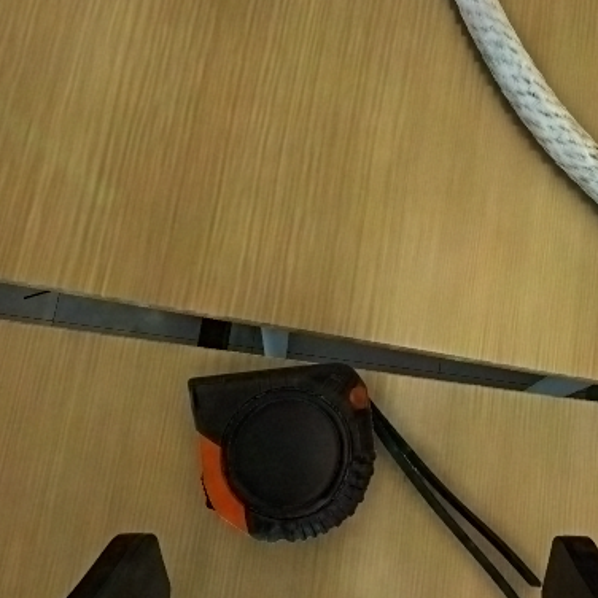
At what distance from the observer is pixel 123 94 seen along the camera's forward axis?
0.789 feet

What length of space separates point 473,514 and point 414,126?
0.204m

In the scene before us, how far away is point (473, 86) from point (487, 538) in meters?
0.240

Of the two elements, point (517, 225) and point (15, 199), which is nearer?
point (517, 225)

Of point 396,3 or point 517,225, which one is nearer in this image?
point 517,225

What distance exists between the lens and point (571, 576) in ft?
0.182

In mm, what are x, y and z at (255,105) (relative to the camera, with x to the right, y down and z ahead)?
(-16, -96, 231)

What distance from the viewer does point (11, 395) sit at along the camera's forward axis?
202mm

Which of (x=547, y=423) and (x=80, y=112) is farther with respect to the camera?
(x=80, y=112)

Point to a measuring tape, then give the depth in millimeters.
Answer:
[318,423], 147 millimeters

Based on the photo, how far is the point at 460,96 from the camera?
0.719ft

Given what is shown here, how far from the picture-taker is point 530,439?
0.162 m

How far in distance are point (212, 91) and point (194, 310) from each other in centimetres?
11.8

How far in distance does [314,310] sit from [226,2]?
0.578ft

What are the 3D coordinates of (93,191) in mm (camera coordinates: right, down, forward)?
(-95, -47, 227)

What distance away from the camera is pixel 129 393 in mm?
195

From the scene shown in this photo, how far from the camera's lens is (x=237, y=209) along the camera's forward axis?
216mm

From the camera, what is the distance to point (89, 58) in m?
0.248
